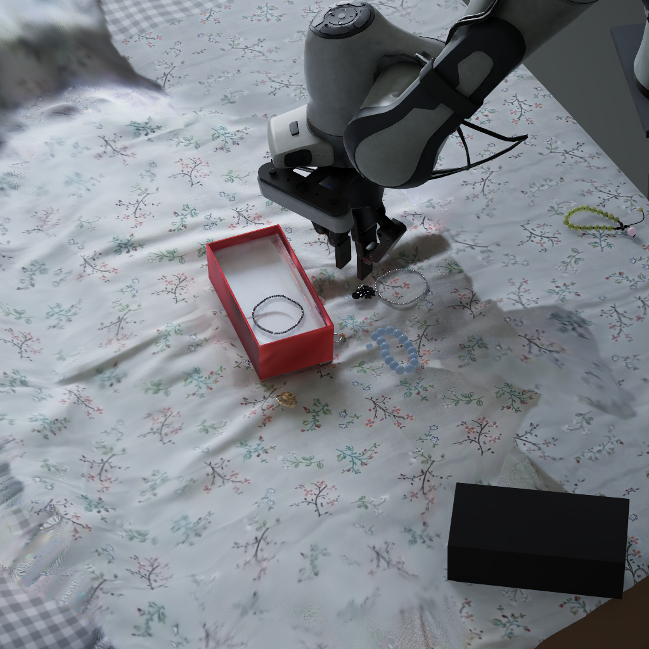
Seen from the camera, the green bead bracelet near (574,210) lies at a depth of 2.92 m.
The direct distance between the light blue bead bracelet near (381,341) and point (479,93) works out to 0.49 m.
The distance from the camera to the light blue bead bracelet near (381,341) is 2.78 m.
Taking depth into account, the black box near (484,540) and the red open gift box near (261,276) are 0.50 m apart.
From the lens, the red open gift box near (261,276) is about 2.82 m away.
